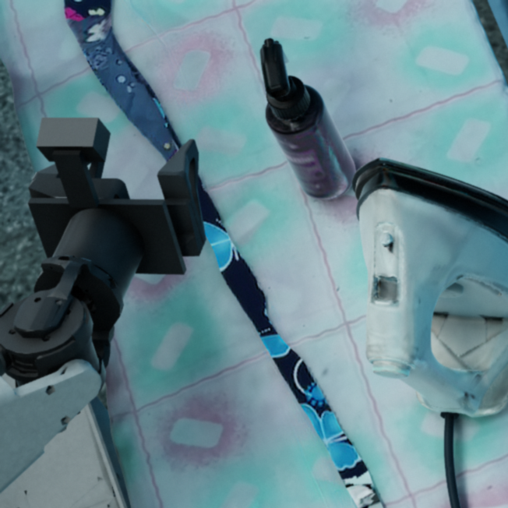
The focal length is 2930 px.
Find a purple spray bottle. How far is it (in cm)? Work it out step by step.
Pixel: (321, 143)
Opposite edges: (286, 158), (338, 131)
Size in the image = sqrt((338 - 286)^2 + (158 - 131)^2) = 59 px
Real size ≈ 4.3 cm
Depth = focal length * real size / size in the image = 2930 * 4.3 / 59 = 213.5 cm
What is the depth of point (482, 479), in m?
2.06
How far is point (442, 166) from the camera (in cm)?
219.7
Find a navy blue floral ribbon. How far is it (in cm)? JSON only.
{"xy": [332, 439], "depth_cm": 210.4}
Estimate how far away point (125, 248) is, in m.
2.04
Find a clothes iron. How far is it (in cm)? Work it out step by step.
Pixel: (489, 315)
Opposite edges: (404, 382), (476, 187)
Size in the image = sqrt((476 - 404)^2 + (382 - 187)^2) = 208 px
Real size ≈ 13.8 cm
Depth = focal length * real size / size in the image = 2930 * 13.8 / 208 = 194.4 cm
